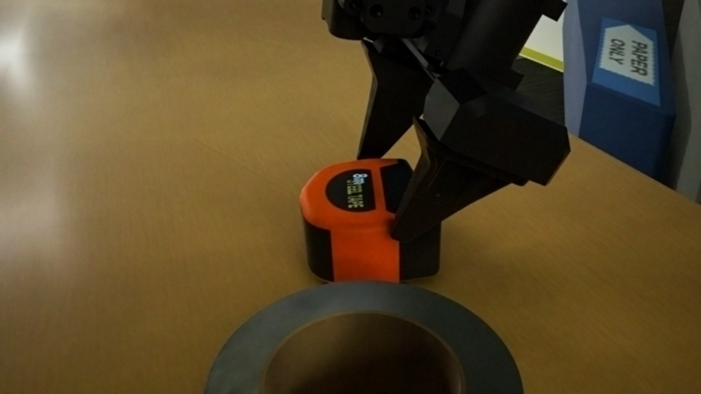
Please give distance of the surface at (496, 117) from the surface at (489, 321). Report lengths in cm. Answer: 12.8
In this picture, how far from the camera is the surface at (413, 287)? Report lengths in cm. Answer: 30.3
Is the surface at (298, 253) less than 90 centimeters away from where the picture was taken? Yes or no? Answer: Yes
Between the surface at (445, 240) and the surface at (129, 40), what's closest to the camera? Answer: surface at (445, 240)
